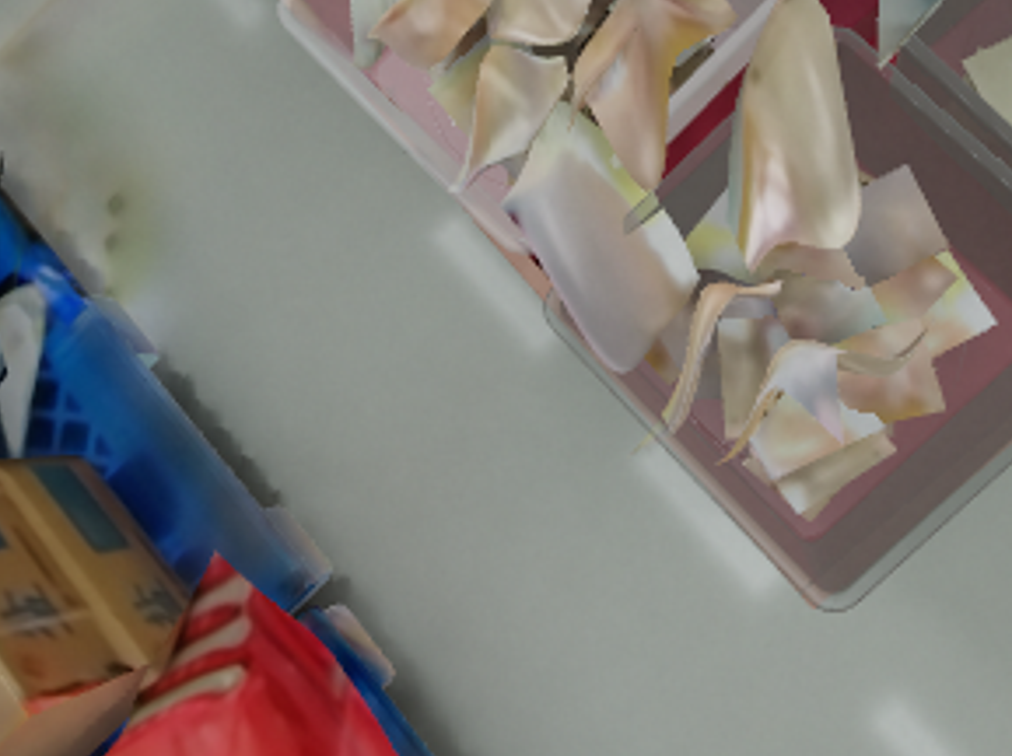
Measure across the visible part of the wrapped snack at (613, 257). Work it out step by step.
Actual size ≈ 16.1 cm
Edge pixels: (535, 140), (661, 329)
Apparent size = √((661 - 535)² + (329 - 140)²) = 227 px
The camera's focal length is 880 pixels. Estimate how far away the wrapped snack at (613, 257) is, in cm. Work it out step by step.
Depth = focal length × actual size / apparent size = 880 × 16.1 / 227 = 62.4 cm
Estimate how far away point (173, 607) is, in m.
1.35
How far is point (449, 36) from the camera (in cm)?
64.3
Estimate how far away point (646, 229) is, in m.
0.64
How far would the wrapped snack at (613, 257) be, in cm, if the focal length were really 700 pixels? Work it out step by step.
Depth = focal length × actual size / apparent size = 700 × 16.1 / 227 = 49.6 cm
